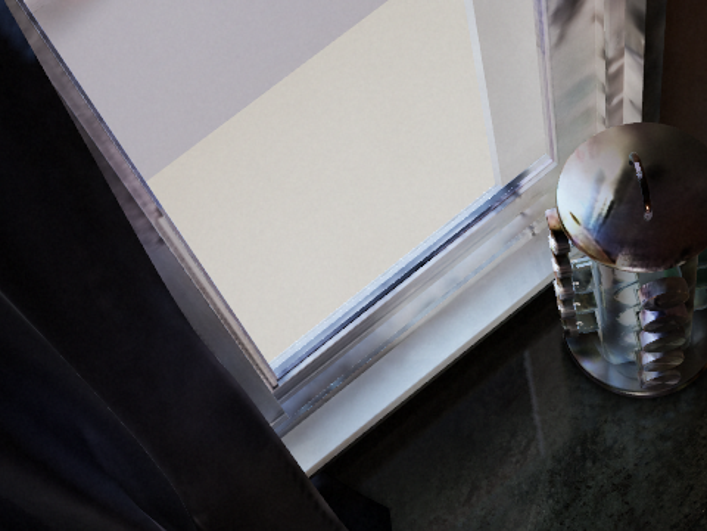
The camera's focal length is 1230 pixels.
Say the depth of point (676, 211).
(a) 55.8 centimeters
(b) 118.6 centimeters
b
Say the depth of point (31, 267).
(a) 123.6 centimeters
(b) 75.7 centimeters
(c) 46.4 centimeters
b
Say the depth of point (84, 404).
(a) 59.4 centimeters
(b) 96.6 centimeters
b
